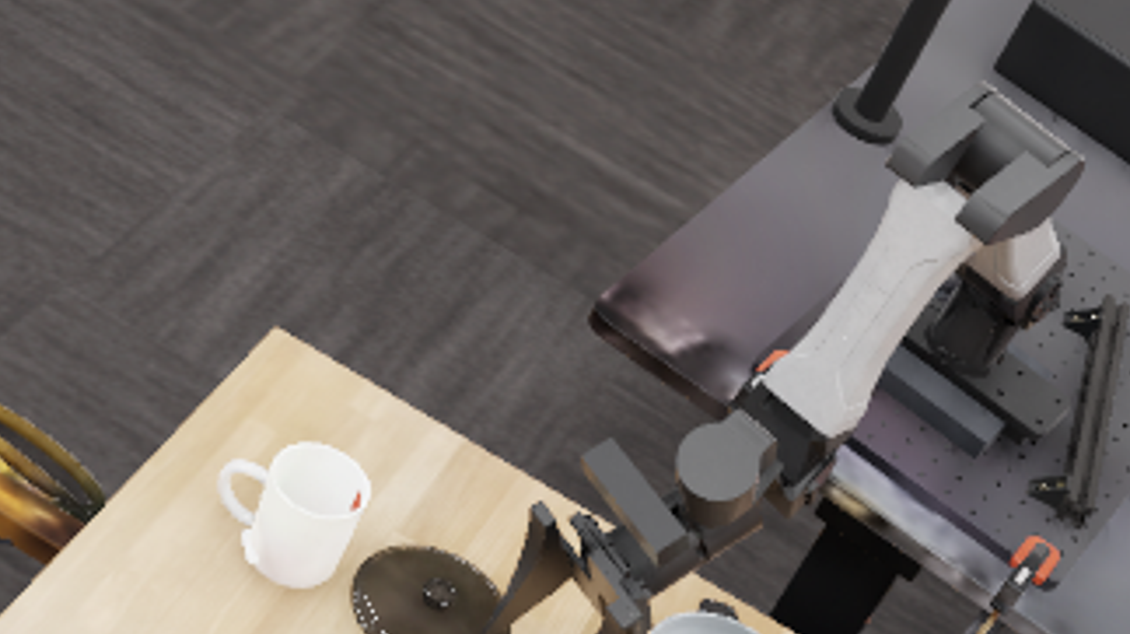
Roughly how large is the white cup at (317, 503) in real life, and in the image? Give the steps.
Actual size ≈ 10.2 cm
Opposite edges: (241, 537), (366, 483)
Apparent size = √((366 - 241)² + (537 - 483)²) = 136 px
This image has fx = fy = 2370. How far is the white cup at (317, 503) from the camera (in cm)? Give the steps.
Distance from the camera = focal length · actual size / apparent size = 2370 · 10.2 / 136 = 177.8 cm
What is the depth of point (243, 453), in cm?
179.7
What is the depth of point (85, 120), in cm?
310.8
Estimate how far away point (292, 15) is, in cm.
343.0
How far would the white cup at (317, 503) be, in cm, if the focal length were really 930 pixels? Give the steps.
Distance from the camera = focal length · actual size / apparent size = 930 · 10.2 / 136 = 69.8 cm
